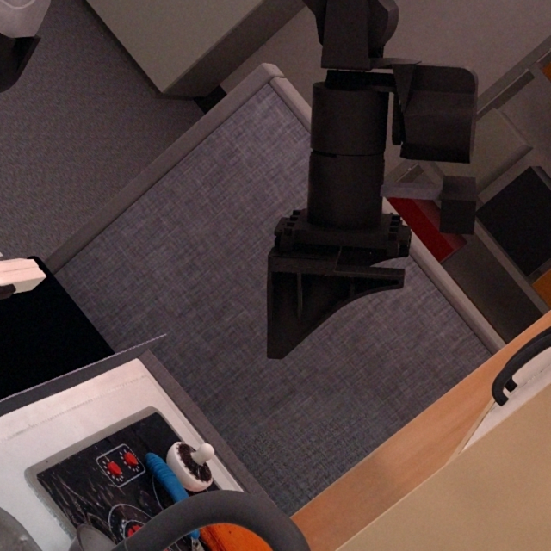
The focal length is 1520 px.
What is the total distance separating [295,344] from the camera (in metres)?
1.143

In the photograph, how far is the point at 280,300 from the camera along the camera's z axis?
3.720 ft

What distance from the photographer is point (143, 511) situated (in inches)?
46.95

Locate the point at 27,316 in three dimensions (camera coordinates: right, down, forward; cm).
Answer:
(-24.6, 4.1, 151.4)

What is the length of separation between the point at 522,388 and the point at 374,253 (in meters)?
0.268

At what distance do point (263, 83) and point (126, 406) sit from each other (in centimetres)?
33.9

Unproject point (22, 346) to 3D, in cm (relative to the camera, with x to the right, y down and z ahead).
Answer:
(-25.2, 7.1, 151.8)

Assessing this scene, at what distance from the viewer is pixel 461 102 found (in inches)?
43.13

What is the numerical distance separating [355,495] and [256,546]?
0.323 ft

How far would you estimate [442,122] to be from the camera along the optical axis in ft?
3.587

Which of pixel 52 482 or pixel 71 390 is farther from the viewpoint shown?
pixel 71 390

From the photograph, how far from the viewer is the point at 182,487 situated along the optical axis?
1.239m

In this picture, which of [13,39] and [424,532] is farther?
[13,39]

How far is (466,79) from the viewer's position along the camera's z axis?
1.096 metres

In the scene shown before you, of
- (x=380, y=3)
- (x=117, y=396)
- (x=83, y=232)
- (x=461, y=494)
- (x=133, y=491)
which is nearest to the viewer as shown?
(x=461, y=494)

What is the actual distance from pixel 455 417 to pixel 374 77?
0.327 meters

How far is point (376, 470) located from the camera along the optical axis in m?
1.314
